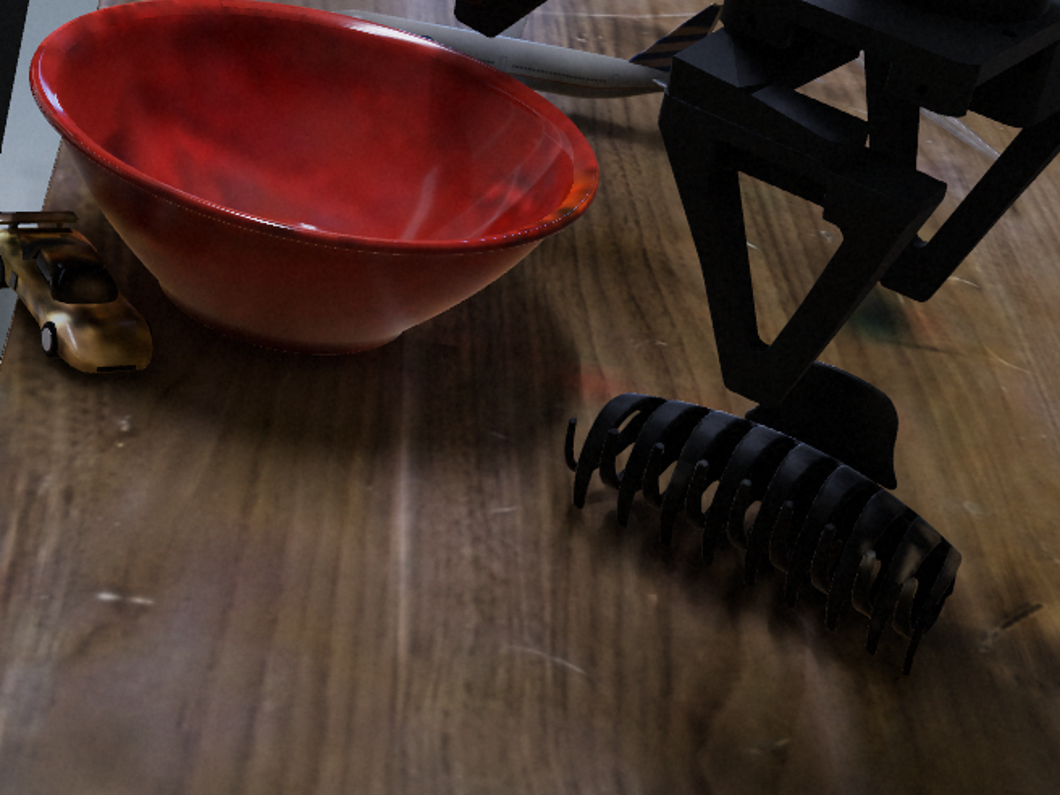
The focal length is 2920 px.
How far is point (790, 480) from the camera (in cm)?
76.1
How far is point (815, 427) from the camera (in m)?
0.787
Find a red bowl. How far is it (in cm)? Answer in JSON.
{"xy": [275, 194], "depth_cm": 88.7}
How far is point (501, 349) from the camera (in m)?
0.861
